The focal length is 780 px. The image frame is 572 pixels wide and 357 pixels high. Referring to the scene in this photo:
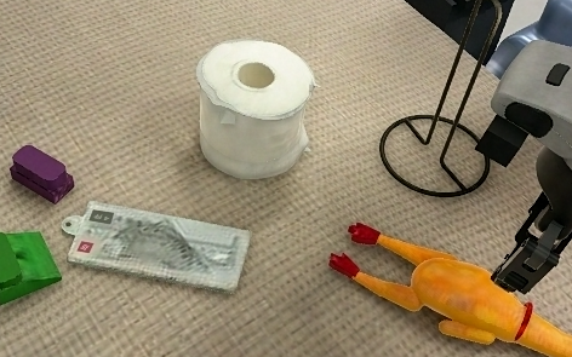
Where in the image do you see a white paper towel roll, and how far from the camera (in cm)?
(233, 73), 84.2 cm

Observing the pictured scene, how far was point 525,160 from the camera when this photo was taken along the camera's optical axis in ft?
3.07

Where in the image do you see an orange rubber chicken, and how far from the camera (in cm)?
[452,284], 74.8 cm

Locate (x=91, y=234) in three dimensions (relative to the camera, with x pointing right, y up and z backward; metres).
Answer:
(-0.203, -0.058, -0.800)

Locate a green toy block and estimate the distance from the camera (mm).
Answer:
[29, 254], 765 mm

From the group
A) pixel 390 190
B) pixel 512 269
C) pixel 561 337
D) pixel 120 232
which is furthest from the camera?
pixel 390 190

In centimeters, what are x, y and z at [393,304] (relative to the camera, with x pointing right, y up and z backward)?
(10.7, -12.6, -79.0)

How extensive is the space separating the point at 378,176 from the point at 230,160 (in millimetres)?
172

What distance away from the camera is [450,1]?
3.709 ft

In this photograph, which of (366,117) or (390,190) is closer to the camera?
(390,190)

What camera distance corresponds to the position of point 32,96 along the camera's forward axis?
93.1 cm

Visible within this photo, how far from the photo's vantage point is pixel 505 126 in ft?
1.77

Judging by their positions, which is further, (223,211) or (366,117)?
(366,117)

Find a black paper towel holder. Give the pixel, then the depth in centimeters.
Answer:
[495, 1], 74.1 centimeters

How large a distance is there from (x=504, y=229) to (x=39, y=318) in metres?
0.50

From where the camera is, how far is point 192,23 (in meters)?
1.05

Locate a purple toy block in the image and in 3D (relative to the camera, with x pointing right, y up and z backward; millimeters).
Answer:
[32,171], at (-271, 8, -811)

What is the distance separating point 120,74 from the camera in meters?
0.97

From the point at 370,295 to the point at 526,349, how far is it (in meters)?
0.16

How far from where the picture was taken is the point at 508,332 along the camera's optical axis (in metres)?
0.75

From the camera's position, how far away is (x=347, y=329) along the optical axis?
2.513ft

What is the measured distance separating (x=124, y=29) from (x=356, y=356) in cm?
54.3
